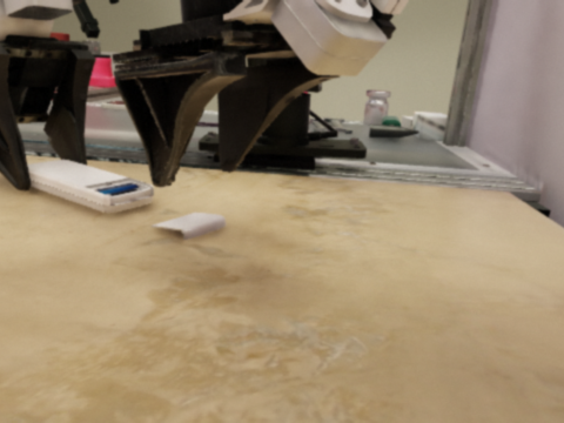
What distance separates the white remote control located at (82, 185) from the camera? 16.1 inches.
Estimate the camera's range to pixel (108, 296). 10.4 inches.
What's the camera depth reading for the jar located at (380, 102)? 41.2 inches.
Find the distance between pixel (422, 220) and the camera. 17.5 inches.
